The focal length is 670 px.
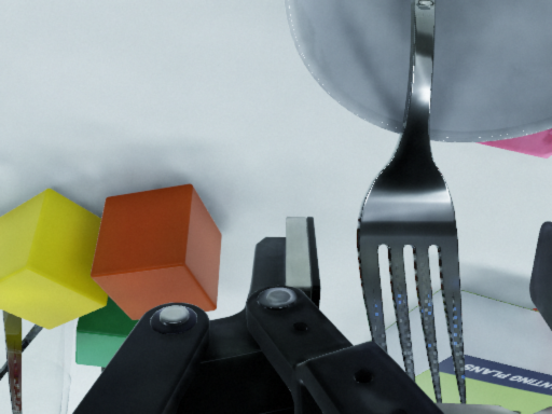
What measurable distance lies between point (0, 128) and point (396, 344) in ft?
0.953

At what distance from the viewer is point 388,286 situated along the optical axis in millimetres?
429

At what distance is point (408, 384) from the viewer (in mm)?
90

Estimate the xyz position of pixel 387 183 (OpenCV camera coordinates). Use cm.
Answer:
(2.7, -0.6, 16.2)

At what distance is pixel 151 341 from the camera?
108 mm

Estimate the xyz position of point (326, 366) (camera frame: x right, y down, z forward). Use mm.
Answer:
(7, 22, 94)

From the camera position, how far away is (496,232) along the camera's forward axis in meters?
0.378

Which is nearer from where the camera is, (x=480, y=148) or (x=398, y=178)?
(x=398, y=178)

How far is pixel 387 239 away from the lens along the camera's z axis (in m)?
0.162

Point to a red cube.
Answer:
(129, 251)

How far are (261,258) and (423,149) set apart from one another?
0.048 meters

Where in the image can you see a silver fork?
(386, 206)

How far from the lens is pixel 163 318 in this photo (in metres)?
0.111

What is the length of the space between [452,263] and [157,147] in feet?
0.635

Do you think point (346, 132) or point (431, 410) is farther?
point (346, 132)

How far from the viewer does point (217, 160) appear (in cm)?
33.0

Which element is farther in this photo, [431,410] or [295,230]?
[295,230]

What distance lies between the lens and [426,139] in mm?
160

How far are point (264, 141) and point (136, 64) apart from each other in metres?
0.072
